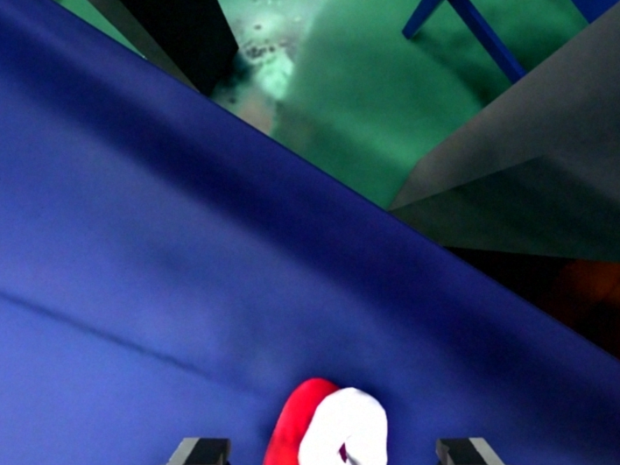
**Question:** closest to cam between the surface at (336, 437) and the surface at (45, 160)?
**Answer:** the surface at (336, 437)

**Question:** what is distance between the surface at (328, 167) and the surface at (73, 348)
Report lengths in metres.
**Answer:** around 0.729 m

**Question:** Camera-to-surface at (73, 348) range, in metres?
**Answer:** around 0.146 m

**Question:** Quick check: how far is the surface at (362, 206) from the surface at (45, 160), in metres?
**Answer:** around 0.126 m

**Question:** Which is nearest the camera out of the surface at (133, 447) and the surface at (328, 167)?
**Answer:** the surface at (133, 447)

